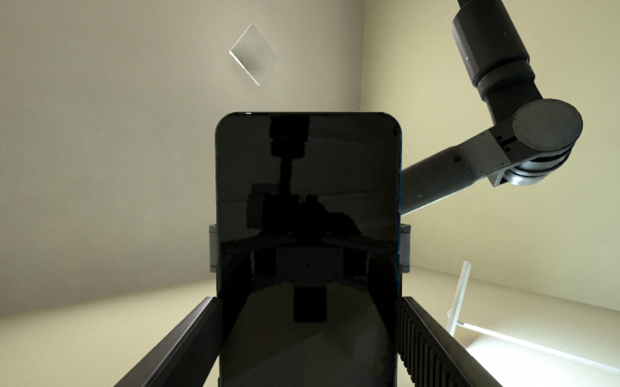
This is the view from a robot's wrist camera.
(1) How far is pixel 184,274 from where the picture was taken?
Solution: Roughly 1.55 m.
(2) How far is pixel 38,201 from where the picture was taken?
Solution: Roughly 1.15 m.
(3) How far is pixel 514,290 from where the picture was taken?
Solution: Roughly 1.68 m.
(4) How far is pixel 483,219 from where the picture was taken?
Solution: Roughly 1.85 m.
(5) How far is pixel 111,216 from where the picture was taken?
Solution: Roughly 1.32 m.
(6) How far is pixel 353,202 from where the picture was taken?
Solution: Roughly 0.13 m.
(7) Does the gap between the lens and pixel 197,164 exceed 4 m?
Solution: No.
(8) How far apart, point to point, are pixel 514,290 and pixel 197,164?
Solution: Roughly 1.80 m.
